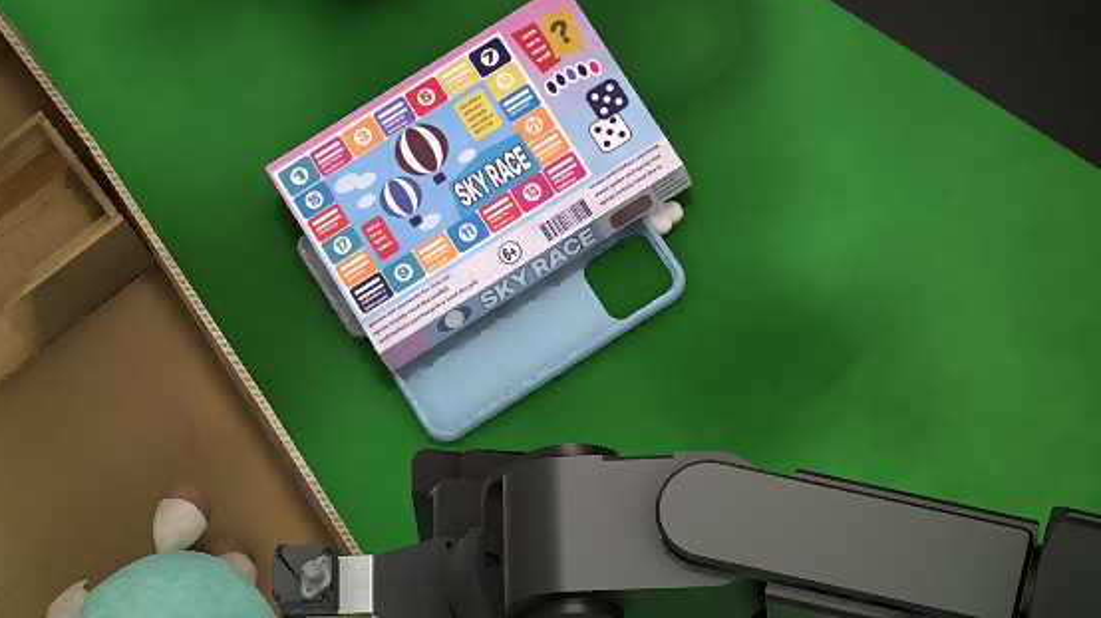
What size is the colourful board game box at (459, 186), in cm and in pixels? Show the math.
Real size ≈ 17.7 cm
Endpoints: (327, 270), (629, 81)
Size in pixels = √((629 - 327)² + (270 - 81)²) = 356 px
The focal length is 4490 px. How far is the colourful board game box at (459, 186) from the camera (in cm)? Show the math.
Distance from the camera = focal length · real size / size in pixels = 4490 · 17.7 / 356 = 223.2 cm
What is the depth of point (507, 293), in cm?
223.5
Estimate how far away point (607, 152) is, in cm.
222.8
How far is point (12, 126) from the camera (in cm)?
234.8
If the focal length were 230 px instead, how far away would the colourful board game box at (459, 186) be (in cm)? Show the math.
Distance from the camera = focal length · real size / size in pixels = 230 · 17.7 / 356 = 11.4 cm
